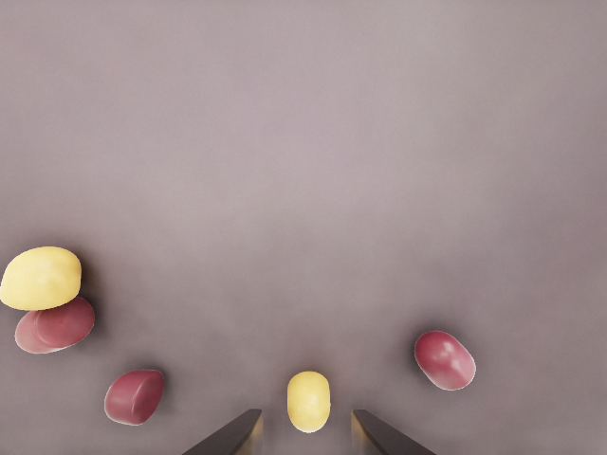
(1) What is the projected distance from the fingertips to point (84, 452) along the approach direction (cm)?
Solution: That'd be 1.7 cm.
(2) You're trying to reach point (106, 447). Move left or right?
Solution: I'm going with left.
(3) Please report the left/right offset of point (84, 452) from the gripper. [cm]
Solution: Just about 7.9 cm to the left.
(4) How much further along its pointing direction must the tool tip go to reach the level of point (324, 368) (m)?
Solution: Something like 0.006 m.
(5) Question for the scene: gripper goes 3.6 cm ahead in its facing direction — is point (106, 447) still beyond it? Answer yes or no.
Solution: no
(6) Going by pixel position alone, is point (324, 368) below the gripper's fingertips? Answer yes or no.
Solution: No.
